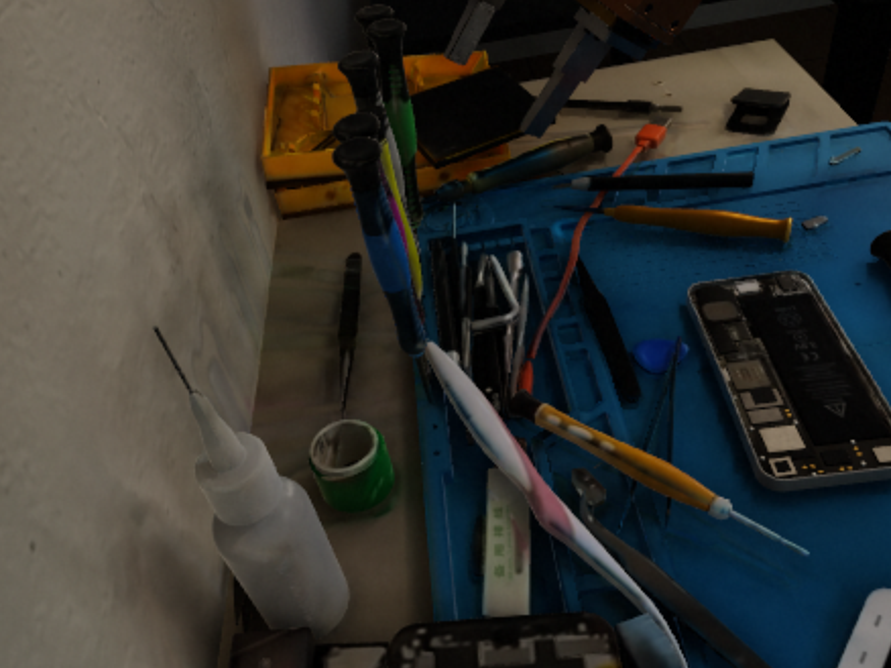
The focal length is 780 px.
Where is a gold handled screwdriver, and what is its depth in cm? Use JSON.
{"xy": [757, 227], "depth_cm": 40.7}
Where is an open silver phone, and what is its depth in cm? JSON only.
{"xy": [806, 402], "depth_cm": 32.7}
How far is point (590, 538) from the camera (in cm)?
28.2
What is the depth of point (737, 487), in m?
0.31
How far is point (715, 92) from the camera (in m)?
0.54
